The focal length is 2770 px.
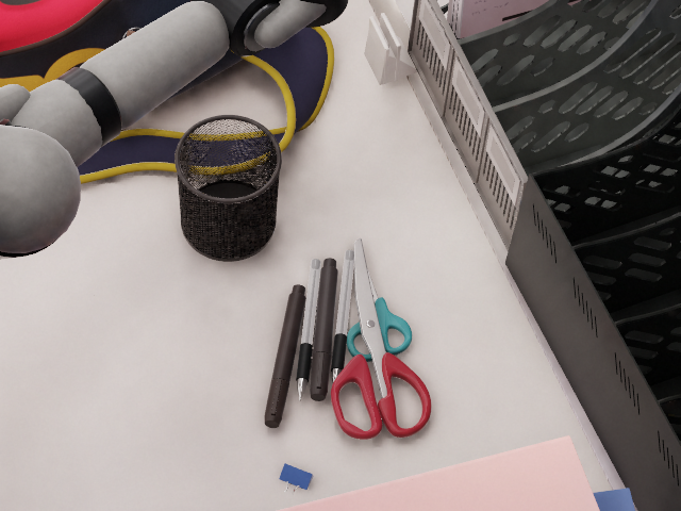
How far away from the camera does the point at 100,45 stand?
2372 millimetres

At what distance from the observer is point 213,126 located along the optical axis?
2.355 meters

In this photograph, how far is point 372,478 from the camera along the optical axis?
2.273 m

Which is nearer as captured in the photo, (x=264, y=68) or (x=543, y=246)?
(x=543, y=246)

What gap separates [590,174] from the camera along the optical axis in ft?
7.582

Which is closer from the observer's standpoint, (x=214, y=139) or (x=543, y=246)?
(x=543, y=246)

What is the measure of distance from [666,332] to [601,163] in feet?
0.516

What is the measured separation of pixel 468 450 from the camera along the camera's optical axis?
7.513 feet

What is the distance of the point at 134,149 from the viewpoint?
2.438 m

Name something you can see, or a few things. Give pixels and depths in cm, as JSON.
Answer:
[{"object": "white angular holder", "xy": [382, 39], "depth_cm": 245.3}, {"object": "red-handled scissors", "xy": [376, 343], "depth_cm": 233.0}, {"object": "turquoise scissors", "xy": [385, 324], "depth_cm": 234.6}, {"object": "black marker", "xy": [326, 283], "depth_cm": 235.5}, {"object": "black mesh pen cup", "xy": [213, 209], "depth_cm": 231.4}]

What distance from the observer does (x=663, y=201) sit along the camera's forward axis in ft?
7.889

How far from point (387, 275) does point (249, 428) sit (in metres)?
0.192

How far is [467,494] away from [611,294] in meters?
0.323

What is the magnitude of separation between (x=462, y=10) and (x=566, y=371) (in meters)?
0.327

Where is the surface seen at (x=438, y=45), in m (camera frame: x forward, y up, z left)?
(2.420, 0.184, -0.086)

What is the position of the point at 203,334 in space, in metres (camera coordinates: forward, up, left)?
(2.342, -0.067, 0.116)

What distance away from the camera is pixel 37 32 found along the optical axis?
2382 millimetres

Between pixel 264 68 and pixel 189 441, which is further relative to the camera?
pixel 264 68
